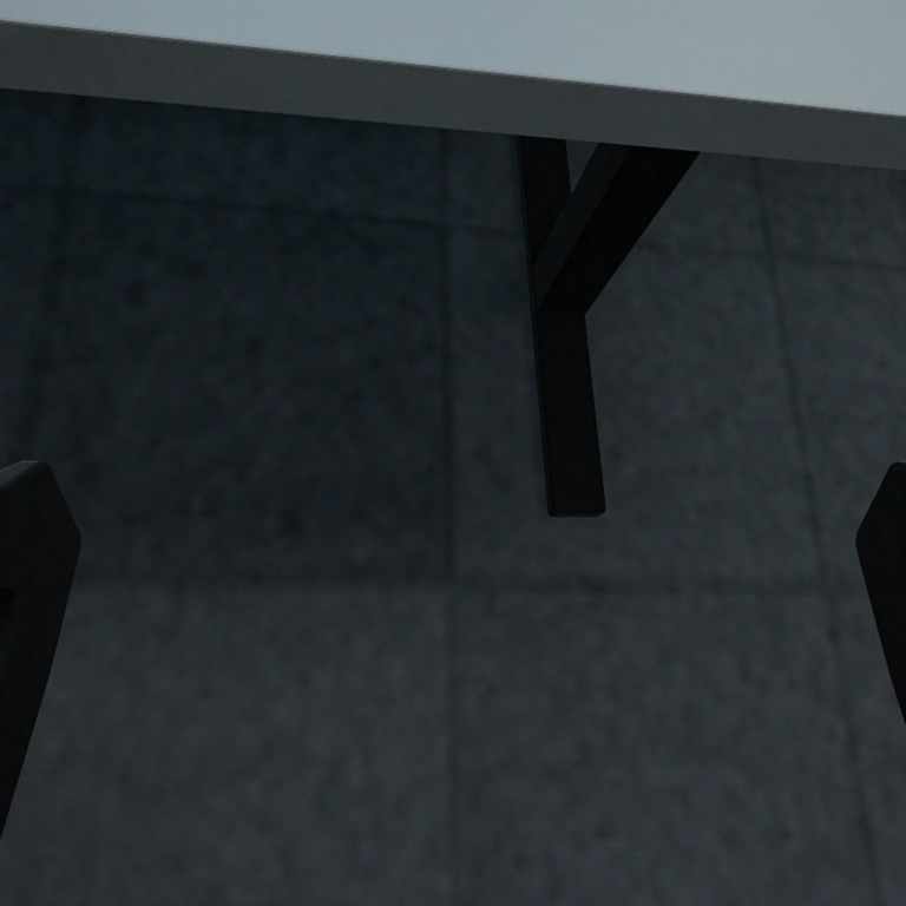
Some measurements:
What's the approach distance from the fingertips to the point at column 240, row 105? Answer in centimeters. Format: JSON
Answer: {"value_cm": 17.5}
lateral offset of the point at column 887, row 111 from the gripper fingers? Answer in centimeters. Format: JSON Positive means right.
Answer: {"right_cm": 13.8}
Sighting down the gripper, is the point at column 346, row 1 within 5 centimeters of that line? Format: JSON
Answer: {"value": true}
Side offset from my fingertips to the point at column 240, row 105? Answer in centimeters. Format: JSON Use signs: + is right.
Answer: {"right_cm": -6.6}
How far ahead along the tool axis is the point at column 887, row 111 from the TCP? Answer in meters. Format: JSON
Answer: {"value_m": 0.191}
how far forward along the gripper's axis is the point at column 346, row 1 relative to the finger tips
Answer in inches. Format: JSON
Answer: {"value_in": 7.3}
